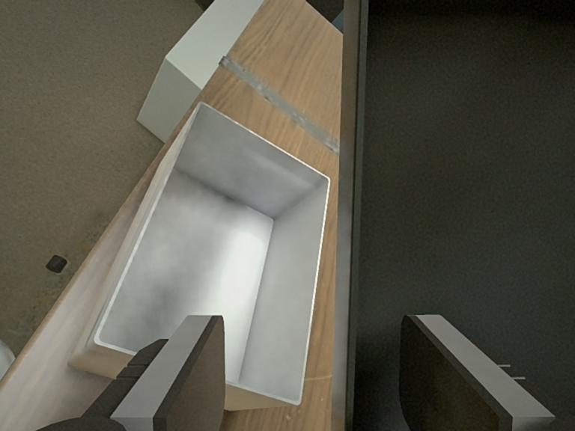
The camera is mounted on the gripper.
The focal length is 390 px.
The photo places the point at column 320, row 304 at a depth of 34.5 cm.
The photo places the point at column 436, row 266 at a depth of 8.8 cm.
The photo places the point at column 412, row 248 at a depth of 8.8 cm.
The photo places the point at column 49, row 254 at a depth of 103.4 cm.
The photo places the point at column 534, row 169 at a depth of 8.5 cm.
